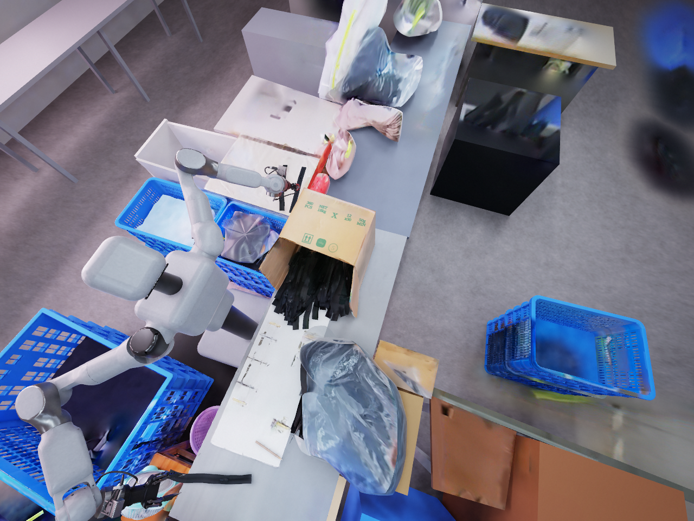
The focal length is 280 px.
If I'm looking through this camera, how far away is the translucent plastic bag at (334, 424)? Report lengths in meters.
around 1.09 metres
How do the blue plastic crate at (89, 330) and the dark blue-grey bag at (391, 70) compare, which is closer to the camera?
the blue plastic crate
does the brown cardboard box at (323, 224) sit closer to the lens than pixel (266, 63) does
yes
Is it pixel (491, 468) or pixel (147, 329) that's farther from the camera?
pixel (491, 468)
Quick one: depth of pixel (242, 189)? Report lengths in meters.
around 1.73 metres
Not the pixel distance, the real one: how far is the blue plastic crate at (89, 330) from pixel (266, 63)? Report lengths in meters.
around 2.66 metres
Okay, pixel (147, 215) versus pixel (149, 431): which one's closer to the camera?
pixel (149, 431)
